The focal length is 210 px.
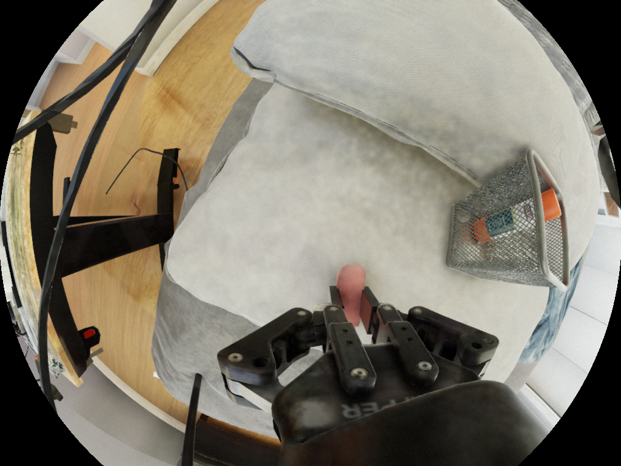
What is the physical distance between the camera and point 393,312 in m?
0.11

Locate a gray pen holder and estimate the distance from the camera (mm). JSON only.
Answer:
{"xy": [463, 262], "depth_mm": 154}

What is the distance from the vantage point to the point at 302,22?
0.259 feet

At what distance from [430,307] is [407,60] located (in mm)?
208

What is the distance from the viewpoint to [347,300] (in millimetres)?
154

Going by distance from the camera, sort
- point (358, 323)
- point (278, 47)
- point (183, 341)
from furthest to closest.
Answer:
point (183, 341) > point (358, 323) > point (278, 47)

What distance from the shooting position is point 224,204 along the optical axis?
7.48 inches

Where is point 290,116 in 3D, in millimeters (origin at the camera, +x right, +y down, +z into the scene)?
(-21, -123, 202)

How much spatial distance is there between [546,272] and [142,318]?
5.125ft

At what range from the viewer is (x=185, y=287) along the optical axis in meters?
0.21

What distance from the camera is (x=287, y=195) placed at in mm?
182

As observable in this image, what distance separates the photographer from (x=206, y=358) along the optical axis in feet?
1.31

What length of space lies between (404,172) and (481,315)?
19.4cm

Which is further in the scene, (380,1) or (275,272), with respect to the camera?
(275,272)

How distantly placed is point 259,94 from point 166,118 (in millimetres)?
800

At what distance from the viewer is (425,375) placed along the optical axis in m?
0.06

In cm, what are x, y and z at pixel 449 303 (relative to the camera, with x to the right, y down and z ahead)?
(14.4, 7.4, 18.3)
